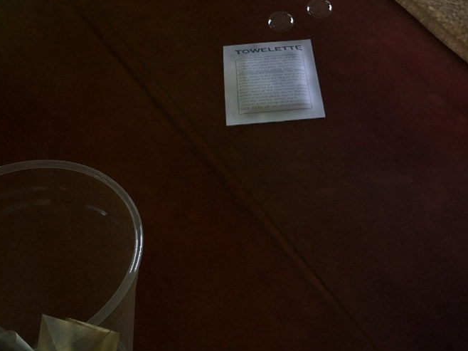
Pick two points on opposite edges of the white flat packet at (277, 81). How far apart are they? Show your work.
Actual size ~ 6.3 cm
Opposite edges: (224, 86), (317, 78)
Apparent size = sqrt((317 - 224)**2 + (86 - 78)**2) = 93 px
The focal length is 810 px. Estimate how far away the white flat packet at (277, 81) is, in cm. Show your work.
Depth = focal length * actual size / apparent size = 810 * 6.3 / 93 = 54.9 cm
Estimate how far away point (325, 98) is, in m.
0.54
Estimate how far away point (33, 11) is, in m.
0.60
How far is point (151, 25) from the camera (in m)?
0.59
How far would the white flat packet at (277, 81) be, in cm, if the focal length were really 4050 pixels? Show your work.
Depth = focal length * actual size / apparent size = 4050 * 6.3 / 93 = 274.4 cm
